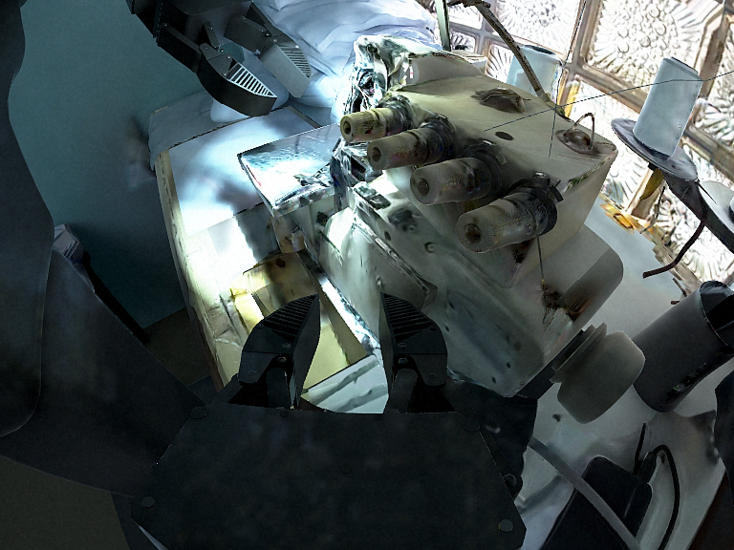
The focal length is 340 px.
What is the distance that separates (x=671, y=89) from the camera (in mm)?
202

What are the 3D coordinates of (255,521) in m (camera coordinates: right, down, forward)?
(-0.021, 0.047, 0.051)

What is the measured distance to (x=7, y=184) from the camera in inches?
5.56

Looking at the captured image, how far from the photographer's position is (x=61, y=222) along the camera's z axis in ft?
2.210

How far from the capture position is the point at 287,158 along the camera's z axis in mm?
279

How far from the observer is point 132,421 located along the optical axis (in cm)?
24.4

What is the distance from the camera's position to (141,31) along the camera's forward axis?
0.517 m

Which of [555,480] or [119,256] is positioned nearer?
[555,480]

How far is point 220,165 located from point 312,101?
21.5cm

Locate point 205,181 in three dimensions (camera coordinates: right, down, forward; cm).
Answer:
(-21.3, -12.2, 40.4)

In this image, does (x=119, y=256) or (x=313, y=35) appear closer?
(x=313, y=35)

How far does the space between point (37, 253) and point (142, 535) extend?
0.697 metres

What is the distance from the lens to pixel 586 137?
14.5 centimetres

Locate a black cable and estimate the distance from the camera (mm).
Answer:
(646,467), 171 mm

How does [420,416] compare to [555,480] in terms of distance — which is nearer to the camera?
[420,416]

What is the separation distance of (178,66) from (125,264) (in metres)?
0.619

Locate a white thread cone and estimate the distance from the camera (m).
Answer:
(658, 133), 0.238 m

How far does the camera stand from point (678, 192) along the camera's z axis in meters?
0.248

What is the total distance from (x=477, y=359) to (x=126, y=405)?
1.001ft

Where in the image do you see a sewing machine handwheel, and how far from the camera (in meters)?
(584, 368), 0.163 meters
